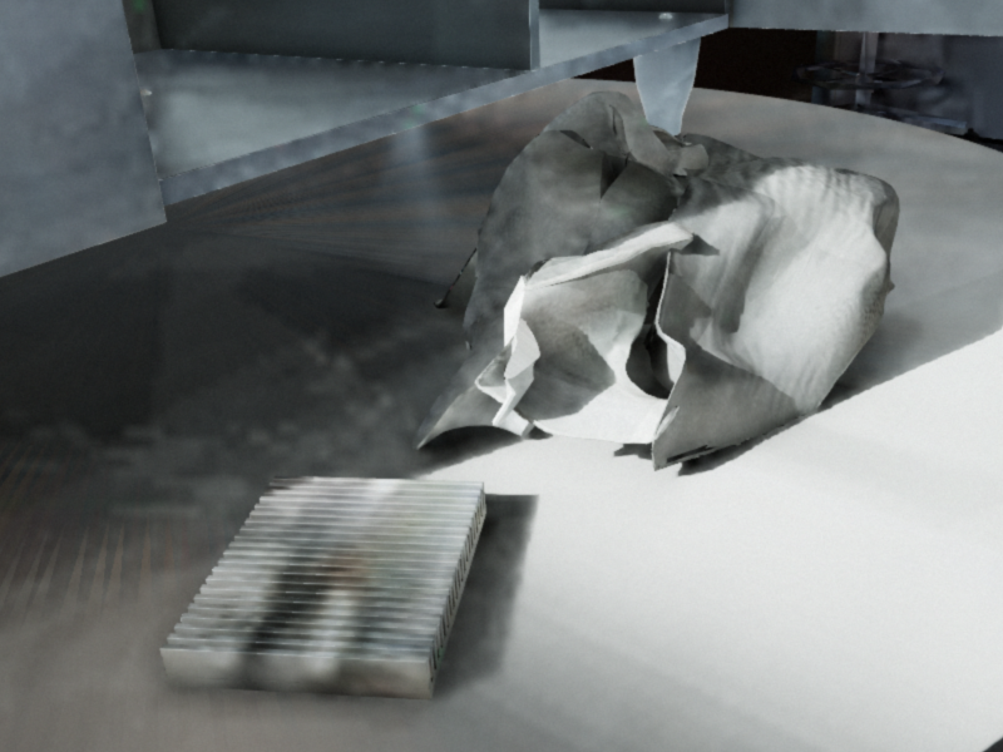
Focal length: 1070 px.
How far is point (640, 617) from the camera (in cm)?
26.0
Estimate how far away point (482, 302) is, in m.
0.356
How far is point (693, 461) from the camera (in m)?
0.327
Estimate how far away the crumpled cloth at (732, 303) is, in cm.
36.7
